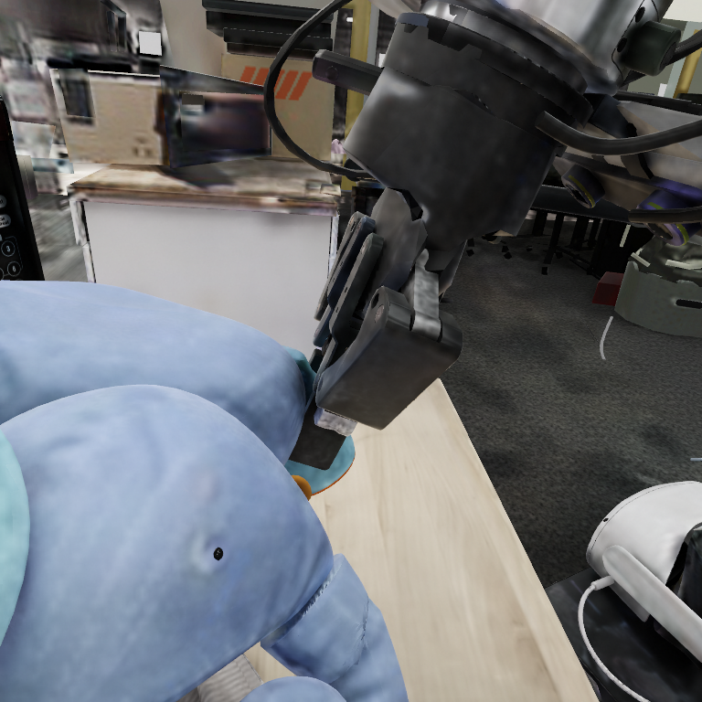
Okay, the surface at column 252, row 533 versus the surface at column 532, row 443: which one's closer to the camera?
surface at column 252, row 533
Check which of the surface at column 236, row 465 and the surface at column 496, row 26 is farther from the camera.
surface at column 496, row 26
what is distance of the surface at column 496, row 566 to the camera
Give it in cm. A rough figure will do.
38
Kindly provide the distance between the surface at column 496, row 26 and the surface at column 128, row 522. Give it in cm. A rough figure will do.
17
Depth reading at the surface at column 359, row 82, in cm? A rough figure will do.
62
Work out how far the surface at column 128, row 522 is from the camera's viewpoint. Give it in cm. A rough figure will do.
11
